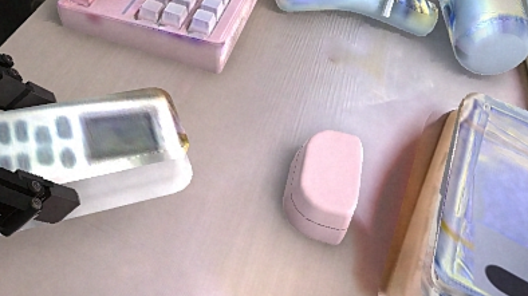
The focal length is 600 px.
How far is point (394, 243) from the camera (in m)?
0.397
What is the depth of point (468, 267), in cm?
34.7
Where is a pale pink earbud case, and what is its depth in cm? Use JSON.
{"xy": [316, 177], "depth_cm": 38.9}
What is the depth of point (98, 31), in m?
0.479
